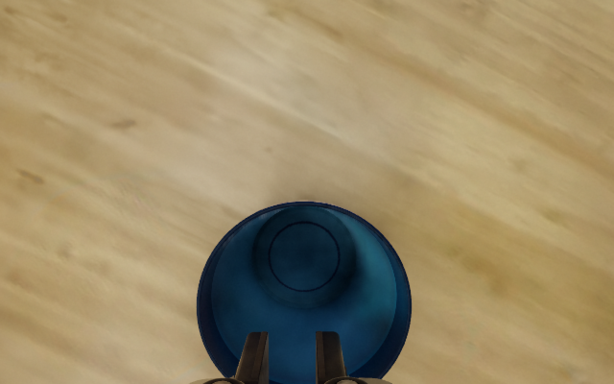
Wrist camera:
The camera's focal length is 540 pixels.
**From fingertips to the spot at [367, 324], what's the distance, in mm?**
approx. 69 mm

**How much should the hand move in the plane at right angles to the fingers to point right at the spot at [196, 184], in mm?**
left by 50 mm, up by 44 mm

**Please tell me how far I should go up or down in the tool frame to center on the spot at [105, 223]. Use mm.**
up by 24 mm

**Test item: indicate whether the spot at [105, 223] is located left or right of the gripper.**
left

**Forward gap along the tool axis between gripper tips and the spot at [105, 223], in mm?**
approx. 111 mm

